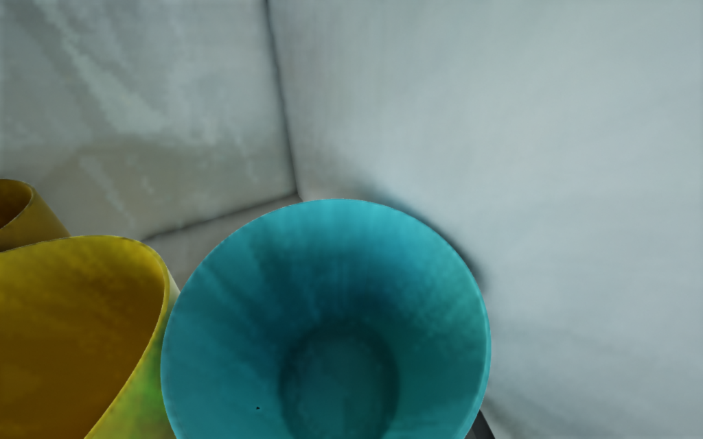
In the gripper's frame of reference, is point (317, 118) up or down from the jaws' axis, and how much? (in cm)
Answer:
11.0 cm up
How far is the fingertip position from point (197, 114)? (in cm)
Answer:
19.4 cm
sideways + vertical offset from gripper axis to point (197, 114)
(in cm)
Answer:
10.9 cm left and 11.5 cm up
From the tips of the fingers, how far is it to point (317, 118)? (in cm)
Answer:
14.0 cm
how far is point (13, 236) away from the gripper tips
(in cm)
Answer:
13.4 cm
